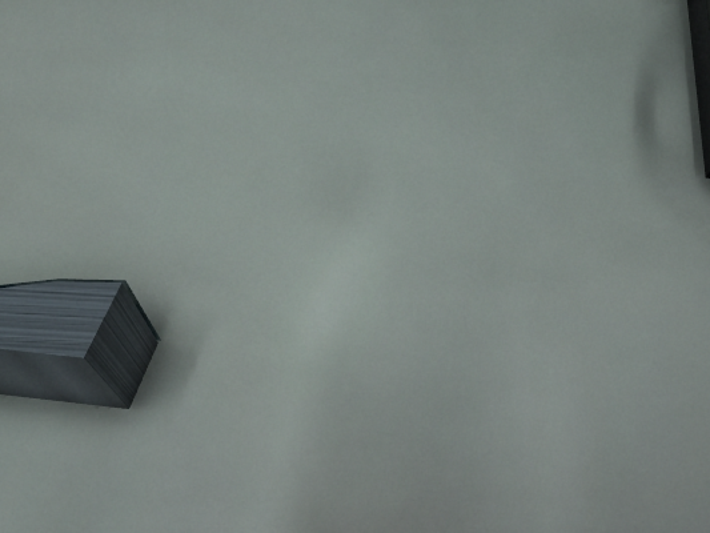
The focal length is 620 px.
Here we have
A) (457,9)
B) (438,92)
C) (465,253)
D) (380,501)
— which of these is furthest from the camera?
(457,9)

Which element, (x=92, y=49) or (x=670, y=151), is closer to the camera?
(x=670, y=151)

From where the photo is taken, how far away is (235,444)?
4.69 inches

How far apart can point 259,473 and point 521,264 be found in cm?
7.4

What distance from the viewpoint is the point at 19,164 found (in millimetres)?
157

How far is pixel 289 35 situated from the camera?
18.6cm

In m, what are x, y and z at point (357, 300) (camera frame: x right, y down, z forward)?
(0.001, 0.008, 0.136)

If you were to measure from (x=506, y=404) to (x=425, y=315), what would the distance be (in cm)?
2.5

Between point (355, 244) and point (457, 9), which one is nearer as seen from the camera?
point (355, 244)

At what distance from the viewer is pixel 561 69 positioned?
178 mm

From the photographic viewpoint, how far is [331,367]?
128 mm

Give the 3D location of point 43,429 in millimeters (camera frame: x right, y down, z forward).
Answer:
(-61, 32, 120)

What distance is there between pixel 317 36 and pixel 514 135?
6.7 centimetres

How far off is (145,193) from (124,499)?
0.073 meters

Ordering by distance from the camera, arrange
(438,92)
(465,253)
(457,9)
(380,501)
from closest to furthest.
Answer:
(380,501), (465,253), (438,92), (457,9)

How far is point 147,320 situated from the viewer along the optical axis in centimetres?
12.3

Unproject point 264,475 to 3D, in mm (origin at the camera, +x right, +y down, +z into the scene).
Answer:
(-17, 39, 116)

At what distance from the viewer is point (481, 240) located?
0.477 ft

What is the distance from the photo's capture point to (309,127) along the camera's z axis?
16.5 cm

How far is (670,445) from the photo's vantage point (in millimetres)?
120

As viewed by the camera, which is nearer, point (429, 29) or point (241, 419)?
point (241, 419)

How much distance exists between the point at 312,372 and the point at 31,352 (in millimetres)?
52

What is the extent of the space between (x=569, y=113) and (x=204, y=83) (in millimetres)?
102
